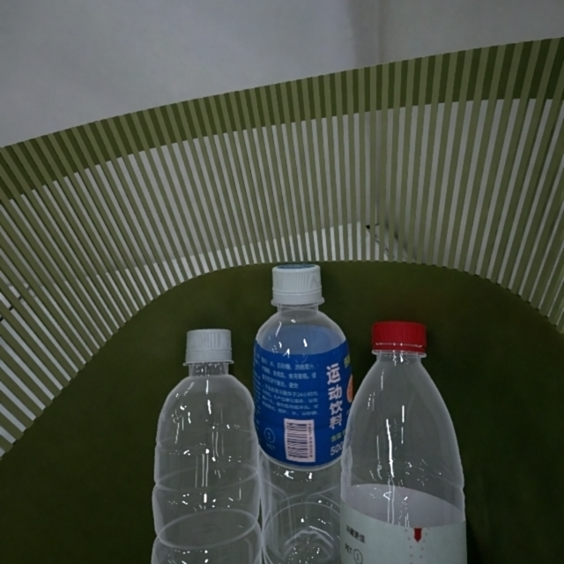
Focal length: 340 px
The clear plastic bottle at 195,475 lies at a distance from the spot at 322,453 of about 7cm.
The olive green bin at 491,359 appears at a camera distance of 19cm.
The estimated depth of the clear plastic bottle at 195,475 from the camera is 19cm.
